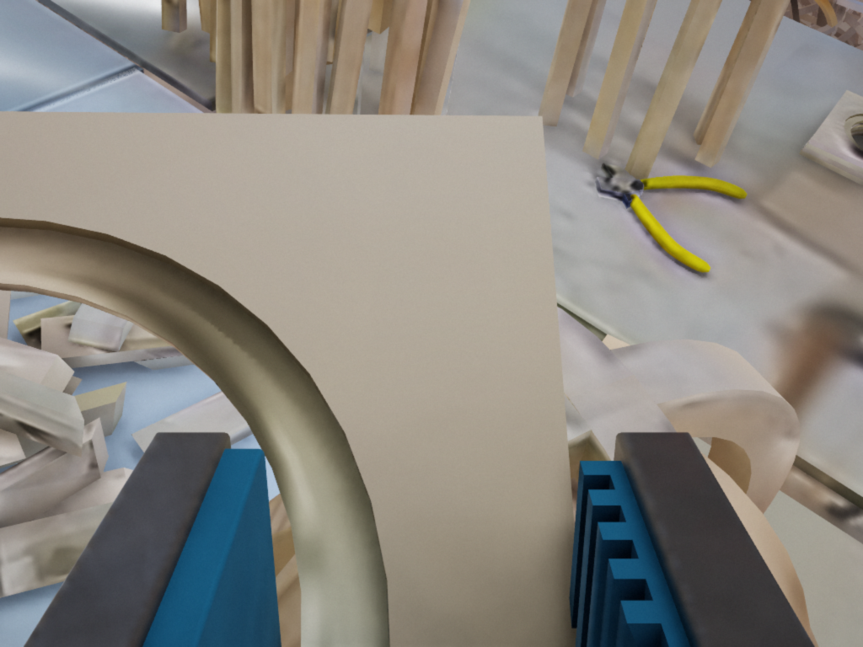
gripper approach distance the block @ x=59, y=430 (centimetres): 29.4
TCP lateral offset to the block @ x=59, y=430 (centimetres; count right as positive): -17.2
